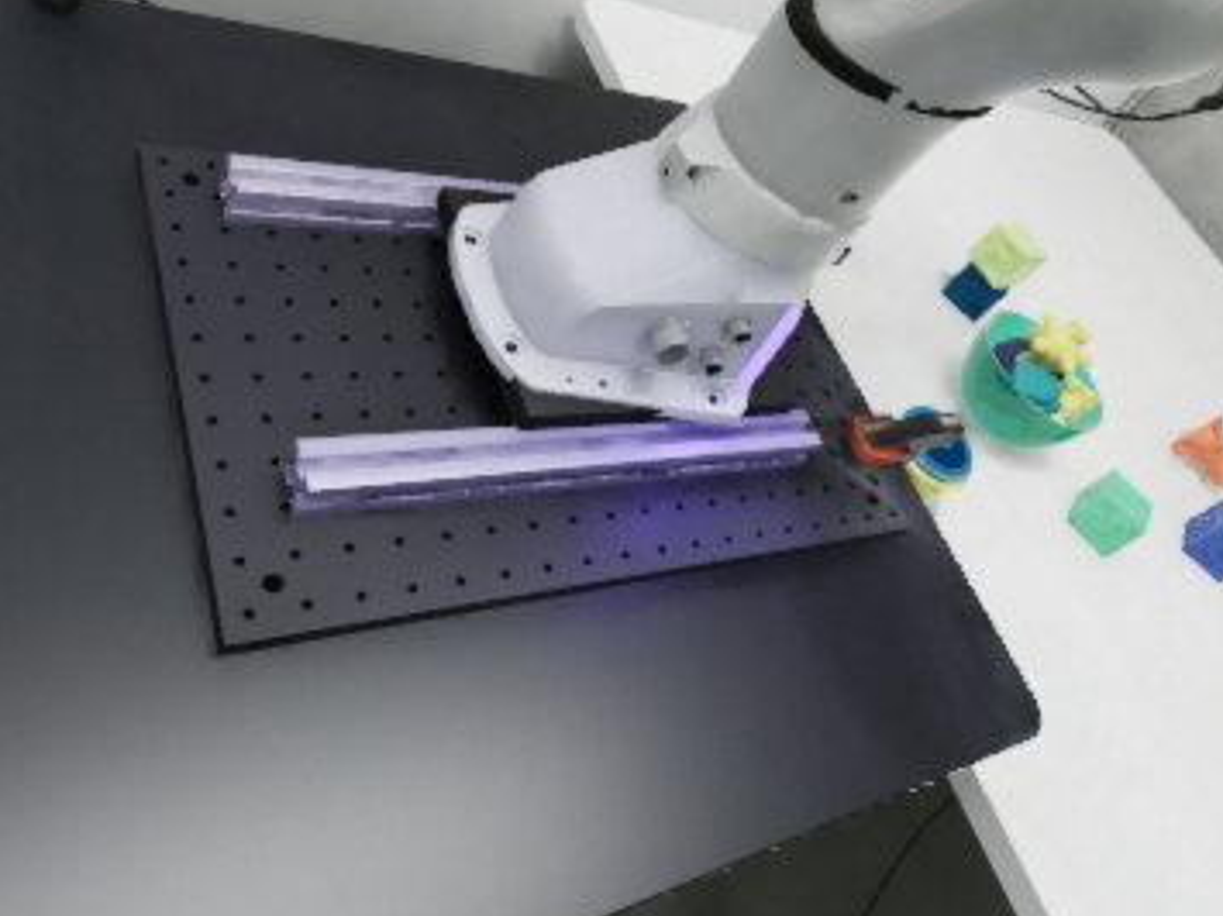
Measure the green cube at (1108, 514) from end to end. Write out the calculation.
Actual size ~ 7.0 cm
Endpoints: (1085, 538), (1134, 489)
Size in the image = sqrt((1134 - 1085)**2 + (538 - 489)**2) = 69 px
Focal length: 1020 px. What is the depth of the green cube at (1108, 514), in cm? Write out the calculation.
Distance from the camera = focal length * actual size / size in the image = 1020 * 7.0 / 69 = 103.5 cm
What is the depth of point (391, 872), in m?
0.421
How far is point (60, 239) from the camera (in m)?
0.529
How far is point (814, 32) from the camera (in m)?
0.492
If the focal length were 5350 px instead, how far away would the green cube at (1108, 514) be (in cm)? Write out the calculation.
Distance from the camera = focal length * actual size / size in the image = 5350 * 7.0 / 69 = 542.8 cm
